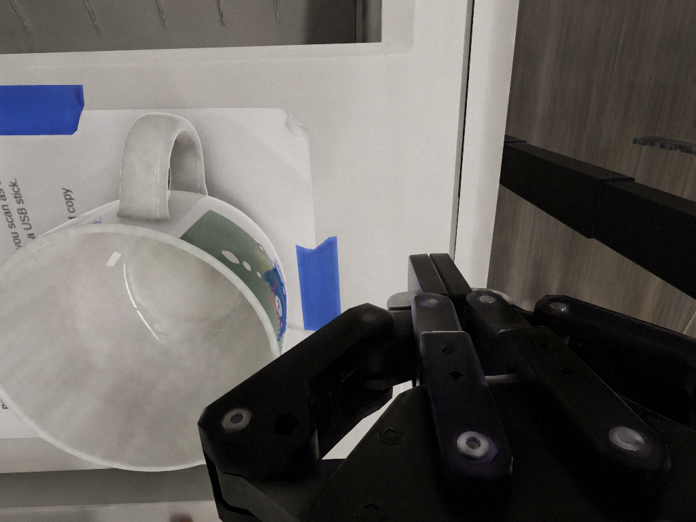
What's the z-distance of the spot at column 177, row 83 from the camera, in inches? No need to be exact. 9 in
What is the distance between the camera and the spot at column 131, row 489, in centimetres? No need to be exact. 32 cm
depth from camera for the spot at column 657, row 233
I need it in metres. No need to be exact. 0.43 m
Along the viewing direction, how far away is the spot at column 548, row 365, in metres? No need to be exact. 0.09 m
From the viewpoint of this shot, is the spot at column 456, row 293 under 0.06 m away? No
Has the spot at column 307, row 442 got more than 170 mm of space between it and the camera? No
